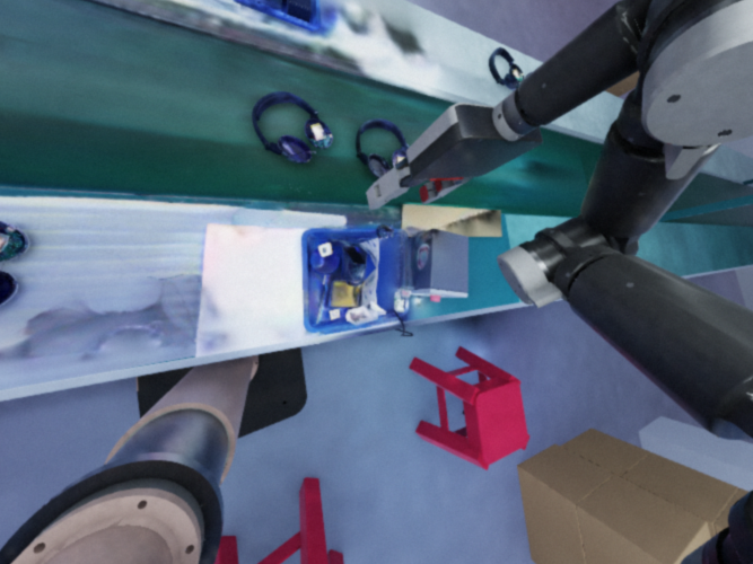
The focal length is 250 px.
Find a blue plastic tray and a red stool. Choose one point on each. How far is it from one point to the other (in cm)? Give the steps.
Blue plastic tray: at (392, 258), depth ≈ 69.6 cm
Red stool: at (499, 401), depth ≈ 113.1 cm
Difference across the image ≈ 81.8 cm
Depth difference = 113.1 - 69.6 = 43.5 cm
Straight-line distance = √(difference across the image² + depth difference²) = √(81.8² + 43.5²) = 92.6 cm
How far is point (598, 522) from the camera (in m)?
1.231
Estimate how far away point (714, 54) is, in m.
0.109
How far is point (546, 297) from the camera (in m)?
0.288
